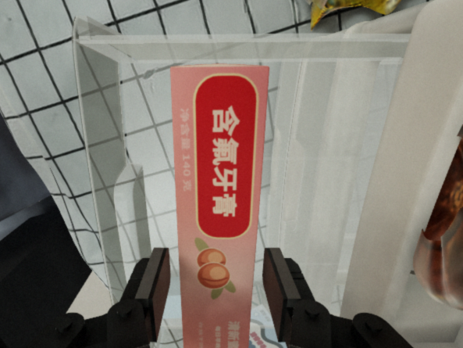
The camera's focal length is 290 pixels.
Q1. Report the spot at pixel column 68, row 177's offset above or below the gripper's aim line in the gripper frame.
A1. Shift 0.015 metres down.

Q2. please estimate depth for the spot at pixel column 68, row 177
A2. Roughly 0.311 metres.

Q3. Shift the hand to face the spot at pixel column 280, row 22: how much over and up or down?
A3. You'd go 0.059 metres right and 0.132 metres up.

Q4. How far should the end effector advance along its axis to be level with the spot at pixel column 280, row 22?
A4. 0.178 metres.

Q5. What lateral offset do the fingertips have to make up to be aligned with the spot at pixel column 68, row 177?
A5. Something like 0.160 metres left.

